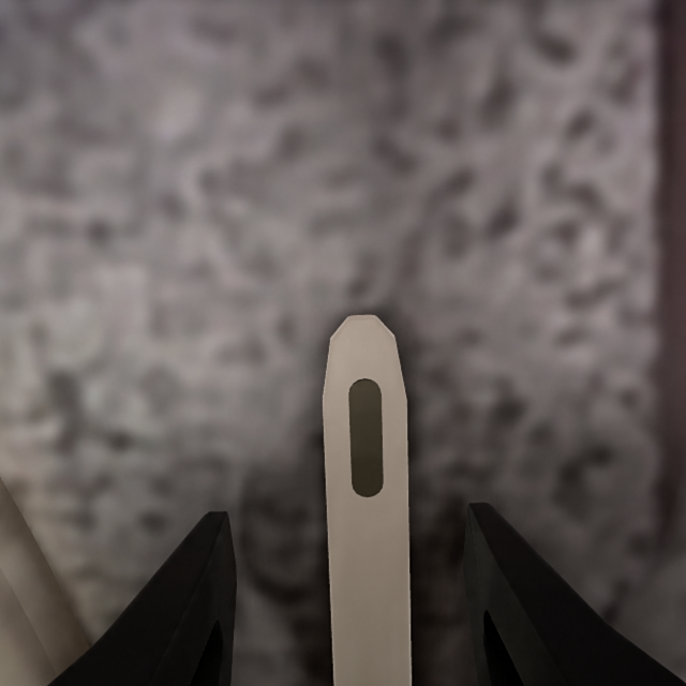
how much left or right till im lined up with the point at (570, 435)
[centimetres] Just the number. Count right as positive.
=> 3
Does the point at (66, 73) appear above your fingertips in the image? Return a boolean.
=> True
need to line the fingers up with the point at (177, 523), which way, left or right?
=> left
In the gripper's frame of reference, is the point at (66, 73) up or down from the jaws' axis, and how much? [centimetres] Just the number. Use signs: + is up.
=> 6
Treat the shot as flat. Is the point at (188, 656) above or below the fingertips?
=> Below
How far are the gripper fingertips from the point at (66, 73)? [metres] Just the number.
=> 0.08
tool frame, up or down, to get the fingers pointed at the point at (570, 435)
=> up
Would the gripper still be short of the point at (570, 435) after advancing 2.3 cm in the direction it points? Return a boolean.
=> False
